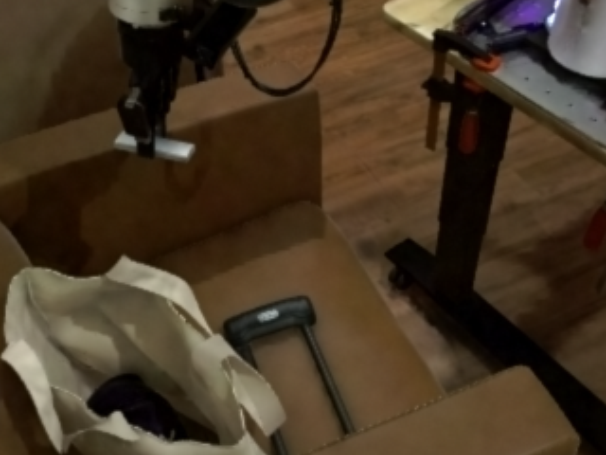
Of the white bag at column 95, row 319 and the point at column 453, row 90, the shallower in depth is the white bag at column 95, row 319.
Checking the point at column 320, row 245 against the point at column 298, row 404, the one with less depth is the point at column 298, row 404.
The point at column 260, row 336 lies at roughly 1.23 meters from the camera.
The depth of the point at column 292, row 251 is 1.37 meters.
The camera sees the point at column 440, row 52 at a depth of 1.28 meters.
From the viewpoint of this photo, the point at column 472, row 143 is 1.36 meters away.
